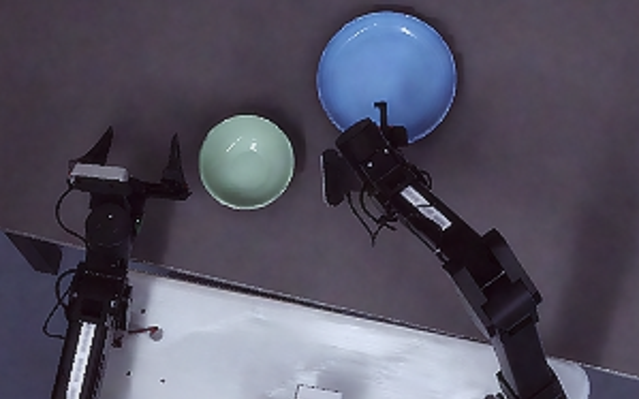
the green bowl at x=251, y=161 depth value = 3.91m.
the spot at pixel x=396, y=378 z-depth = 3.84m.
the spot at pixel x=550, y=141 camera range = 3.90m.
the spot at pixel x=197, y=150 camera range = 3.92m.
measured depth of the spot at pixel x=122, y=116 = 3.93m.
